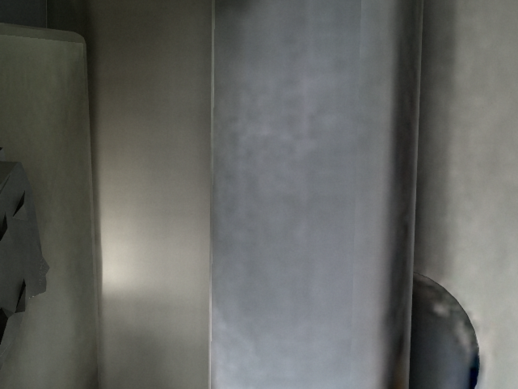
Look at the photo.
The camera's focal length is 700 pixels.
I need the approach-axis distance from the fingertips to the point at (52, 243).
3.8 centimeters
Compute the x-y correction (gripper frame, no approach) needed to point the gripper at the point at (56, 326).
left: 4.1 centimeters; down: 3.8 centimeters
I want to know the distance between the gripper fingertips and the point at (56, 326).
6.4 centimeters
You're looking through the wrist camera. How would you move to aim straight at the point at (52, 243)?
left: 4.1 centimeters; down: 2.5 centimeters
